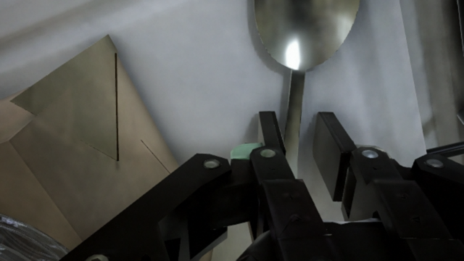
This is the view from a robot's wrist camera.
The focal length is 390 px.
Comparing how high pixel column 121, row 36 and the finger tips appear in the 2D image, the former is higher.
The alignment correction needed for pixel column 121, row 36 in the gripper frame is 2.9 inches left and 1.6 inches up.
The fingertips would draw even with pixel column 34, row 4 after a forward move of 0.6 inches.
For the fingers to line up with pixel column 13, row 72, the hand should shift 4.9 inches left.
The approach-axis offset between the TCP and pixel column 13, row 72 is 0.7 inches.
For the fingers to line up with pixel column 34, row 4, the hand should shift 4.2 inches left.
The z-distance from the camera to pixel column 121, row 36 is 6.5 inches.
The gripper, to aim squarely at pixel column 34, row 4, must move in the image up.
